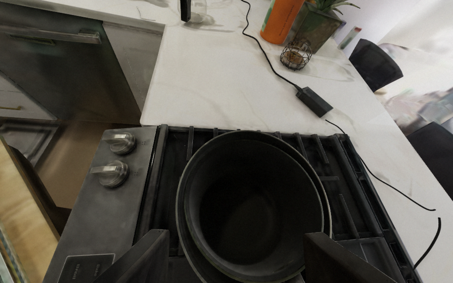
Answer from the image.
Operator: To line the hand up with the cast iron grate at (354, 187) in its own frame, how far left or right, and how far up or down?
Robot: Right 31.7 centimeters; down 2.6 centimeters.
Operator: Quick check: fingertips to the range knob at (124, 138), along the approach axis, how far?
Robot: 23.5 centimeters.
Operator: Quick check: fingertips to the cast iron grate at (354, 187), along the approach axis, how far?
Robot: 31.6 centimeters.
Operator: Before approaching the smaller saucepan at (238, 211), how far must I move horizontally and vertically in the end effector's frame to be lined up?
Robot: Right 1.8 centimeters; down 5.3 centimeters.
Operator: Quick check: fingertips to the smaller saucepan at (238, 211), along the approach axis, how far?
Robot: 22.1 centimeters.
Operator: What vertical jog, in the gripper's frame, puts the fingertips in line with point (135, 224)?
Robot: Down 7.2 centimeters.
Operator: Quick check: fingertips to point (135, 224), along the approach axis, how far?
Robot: 21.2 centimeters.
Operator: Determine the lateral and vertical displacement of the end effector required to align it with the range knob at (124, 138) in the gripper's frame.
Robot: Left 21.7 centimeters; up 8.6 centimeters.
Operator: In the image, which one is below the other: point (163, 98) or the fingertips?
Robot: The fingertips.
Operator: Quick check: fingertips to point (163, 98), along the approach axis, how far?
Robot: 33.2 centimeters.
